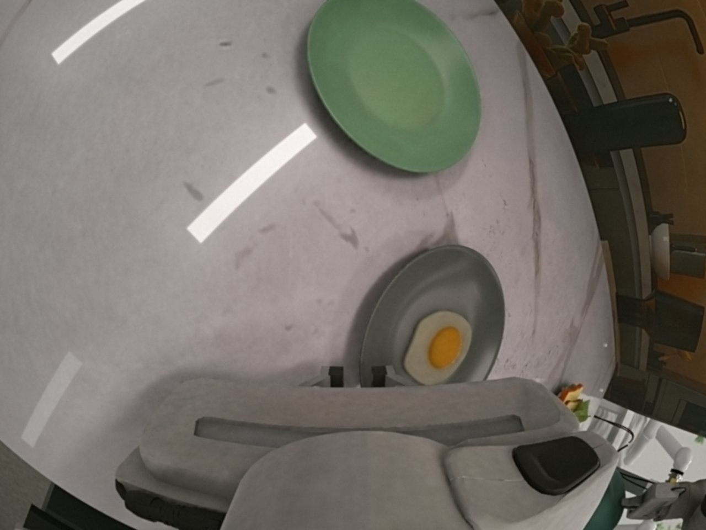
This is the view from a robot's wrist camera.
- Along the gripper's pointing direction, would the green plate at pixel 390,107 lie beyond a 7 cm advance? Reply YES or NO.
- NO
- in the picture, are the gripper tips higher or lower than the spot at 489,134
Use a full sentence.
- In the picture, the gripper tips appear lower than the spot at 489,134.
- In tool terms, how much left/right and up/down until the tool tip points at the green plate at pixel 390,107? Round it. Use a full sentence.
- You point straight at the green plate at pixel 390,107 after moving 3 cm to the right and 20 cm up.
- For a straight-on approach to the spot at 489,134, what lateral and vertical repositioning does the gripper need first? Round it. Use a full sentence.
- Getting the TCP in line with the spot at 489,134 takes 15 cm to the right and 21 cm up.
